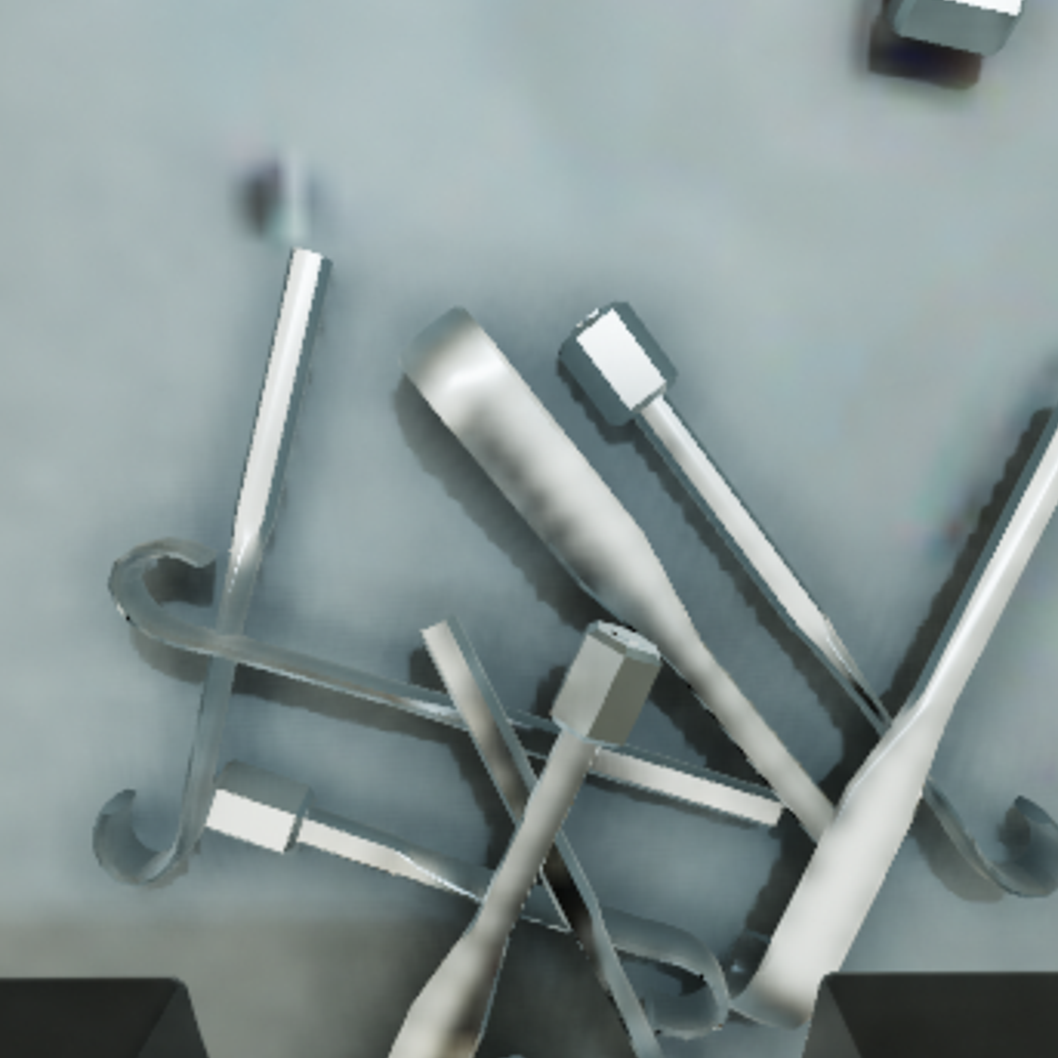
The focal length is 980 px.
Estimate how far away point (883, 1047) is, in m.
0.05
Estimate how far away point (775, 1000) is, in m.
0.14
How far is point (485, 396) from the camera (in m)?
0.12
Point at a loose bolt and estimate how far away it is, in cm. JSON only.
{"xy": [603, 350], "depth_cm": 12.3}
